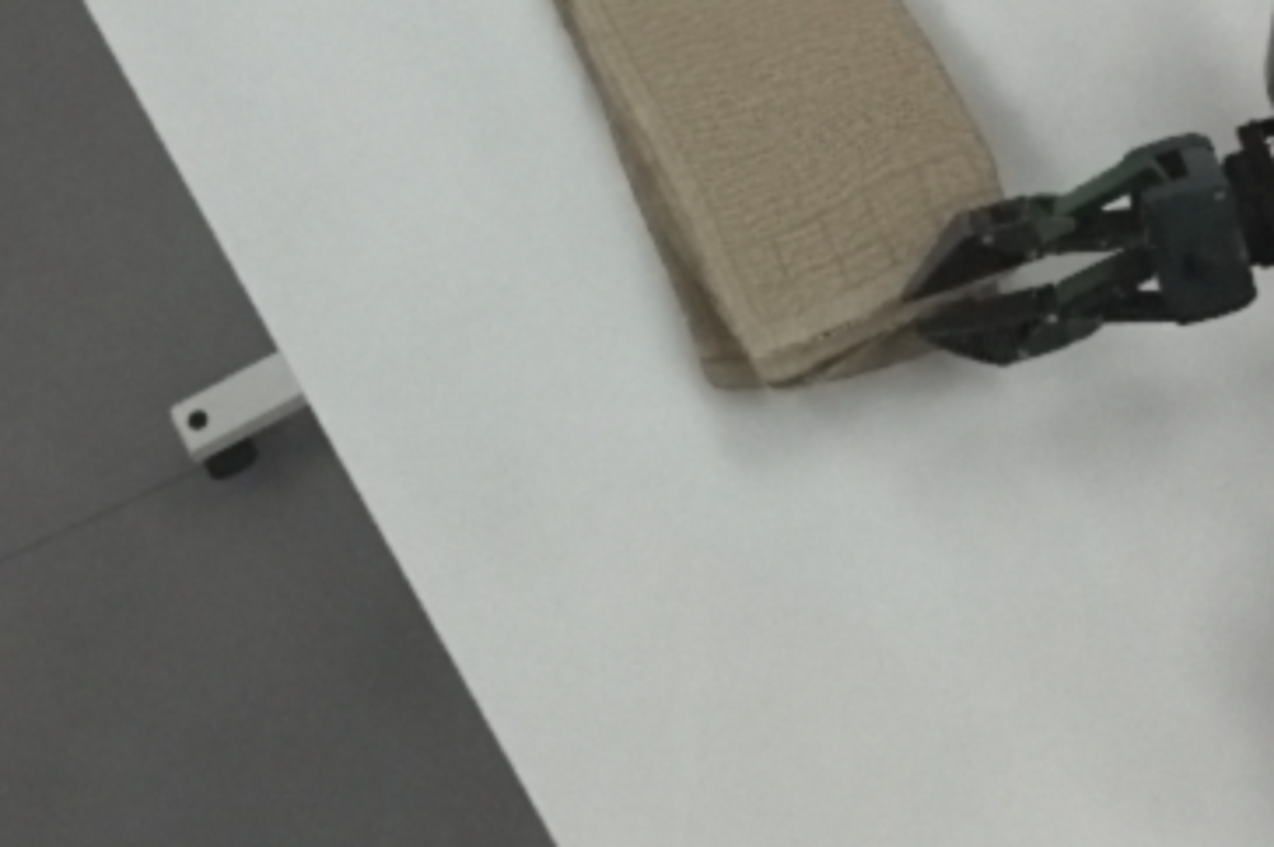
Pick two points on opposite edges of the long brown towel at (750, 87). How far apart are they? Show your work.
Physical span ≈ 17.7 cm
Edges: (616, 145), (912, 19)
Span in the image = √((912 − 616)² + (145 − 19)²) = 322 px
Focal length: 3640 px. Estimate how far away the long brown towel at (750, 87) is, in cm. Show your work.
Depth = focal length × physical span / span in the image = 3640 × 17.7 / 322 = 200.1 cm
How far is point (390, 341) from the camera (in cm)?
196.8
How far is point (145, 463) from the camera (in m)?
2.824
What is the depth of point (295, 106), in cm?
204.6
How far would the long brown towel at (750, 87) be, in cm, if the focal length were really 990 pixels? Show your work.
Depth = focal length × physical span / span in the image = 990 × 17.7 / 322 = 54.4 cm
